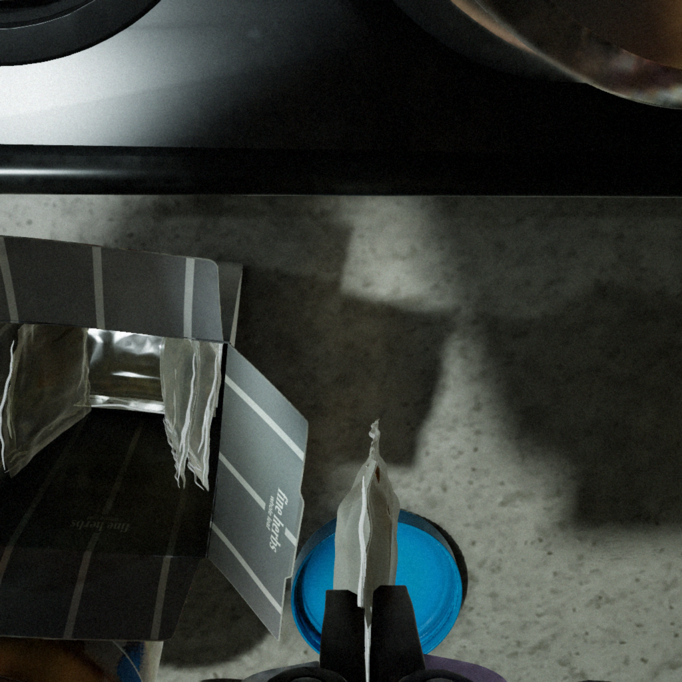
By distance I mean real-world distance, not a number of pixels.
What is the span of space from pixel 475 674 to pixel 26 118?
0.293 m

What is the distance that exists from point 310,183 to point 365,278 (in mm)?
80

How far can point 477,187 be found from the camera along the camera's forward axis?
35.0 centimetres

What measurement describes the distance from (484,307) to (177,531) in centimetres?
19.3

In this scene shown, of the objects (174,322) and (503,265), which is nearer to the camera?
(174,322)

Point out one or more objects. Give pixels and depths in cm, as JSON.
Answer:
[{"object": "wrapped tea bag", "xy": [367, 499], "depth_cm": 13.9}]

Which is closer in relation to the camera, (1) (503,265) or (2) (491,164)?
(2) (491,164)

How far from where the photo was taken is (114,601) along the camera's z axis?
28.5cm

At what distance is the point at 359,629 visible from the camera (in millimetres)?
129

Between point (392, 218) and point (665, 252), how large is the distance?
14.2cm

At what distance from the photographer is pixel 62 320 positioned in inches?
10.71

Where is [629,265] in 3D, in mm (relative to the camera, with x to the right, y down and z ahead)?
(147, -39, 419)

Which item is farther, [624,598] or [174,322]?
[624,598]

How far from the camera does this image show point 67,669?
11.21 inches

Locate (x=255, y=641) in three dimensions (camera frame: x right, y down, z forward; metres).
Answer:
(-0.049, 0.171, 0.467)

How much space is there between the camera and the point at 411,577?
1.512 feet

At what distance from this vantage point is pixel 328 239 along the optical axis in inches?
15.87

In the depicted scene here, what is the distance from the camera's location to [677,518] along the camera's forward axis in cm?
46.5
